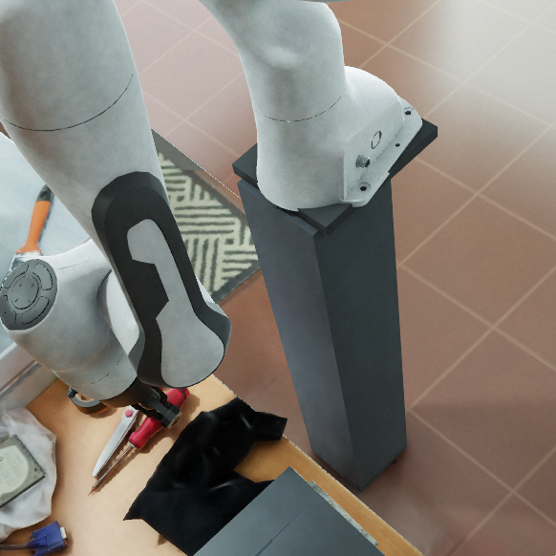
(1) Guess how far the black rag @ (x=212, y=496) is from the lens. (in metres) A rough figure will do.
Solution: 1.00
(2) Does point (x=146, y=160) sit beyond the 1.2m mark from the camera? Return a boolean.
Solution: false
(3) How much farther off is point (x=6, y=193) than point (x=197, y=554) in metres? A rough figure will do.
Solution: 0.43
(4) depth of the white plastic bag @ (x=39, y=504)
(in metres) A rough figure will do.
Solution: 1.04
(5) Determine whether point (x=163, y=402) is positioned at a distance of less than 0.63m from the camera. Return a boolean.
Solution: false
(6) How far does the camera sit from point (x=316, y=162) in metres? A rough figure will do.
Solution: 1.06
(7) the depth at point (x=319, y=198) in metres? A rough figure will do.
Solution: 1.10
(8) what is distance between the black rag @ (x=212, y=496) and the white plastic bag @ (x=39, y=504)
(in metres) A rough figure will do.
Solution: 0.22
